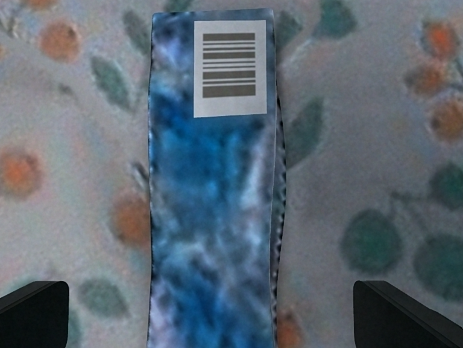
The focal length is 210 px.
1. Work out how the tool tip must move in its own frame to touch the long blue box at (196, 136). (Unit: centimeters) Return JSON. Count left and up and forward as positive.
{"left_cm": 0.8, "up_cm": 5.6, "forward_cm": 1.5}
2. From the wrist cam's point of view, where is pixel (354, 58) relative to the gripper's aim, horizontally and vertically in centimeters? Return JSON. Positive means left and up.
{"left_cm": -6.6, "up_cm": 9.9}
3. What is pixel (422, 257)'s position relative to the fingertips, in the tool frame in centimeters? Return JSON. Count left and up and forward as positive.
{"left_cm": -9.6, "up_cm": 0.2, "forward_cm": 3.5}
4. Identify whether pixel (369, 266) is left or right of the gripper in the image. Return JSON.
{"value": "right"}
